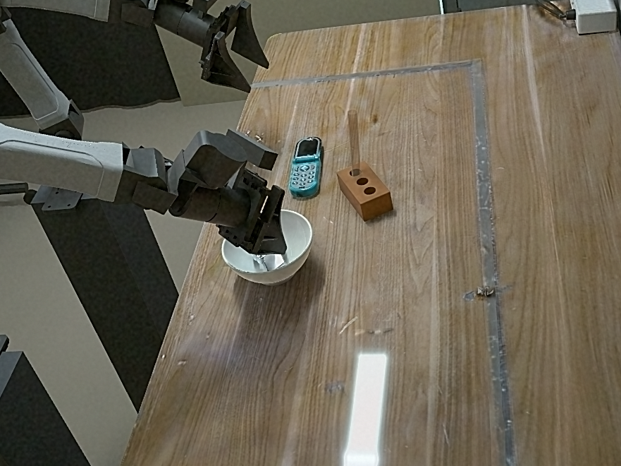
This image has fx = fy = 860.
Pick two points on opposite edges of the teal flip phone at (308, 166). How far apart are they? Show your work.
Physical size: about 5.2 cm
Opposite edges: (292, 165), (320, 168)
Size in pixels = sqrt((320 - 292)^2 + (168 - 165)^2) = 28 px
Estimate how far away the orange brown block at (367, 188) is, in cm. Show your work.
Physical size: about 6.5 cm
Opposite edges: (349, 202), (380, 179)
Size in pixels = sqrt((380 - 349)^2 + (202 - 179)^2) = 39 px
Depth = focal length * physical size / size in pixels = 860 * 6.5 / 39 = 143.3 cm
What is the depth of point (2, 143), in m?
1.033
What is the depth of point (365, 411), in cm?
107.6
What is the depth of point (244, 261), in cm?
131.7
